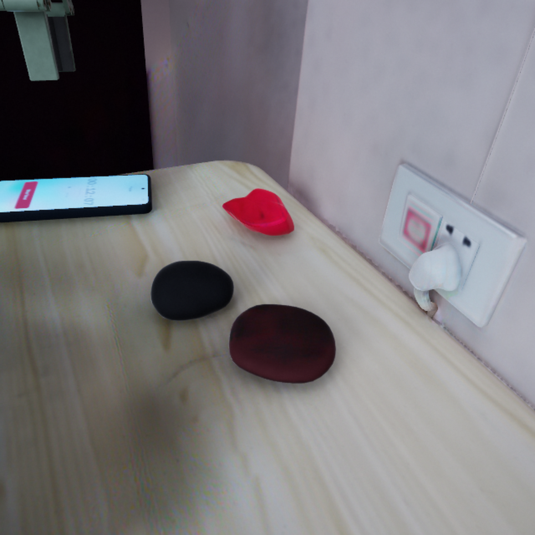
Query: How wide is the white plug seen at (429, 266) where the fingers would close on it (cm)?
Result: 3.3 centimetres
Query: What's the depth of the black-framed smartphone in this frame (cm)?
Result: 50.2 centimetres
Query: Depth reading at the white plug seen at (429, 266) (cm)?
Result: 33.0 centimetres
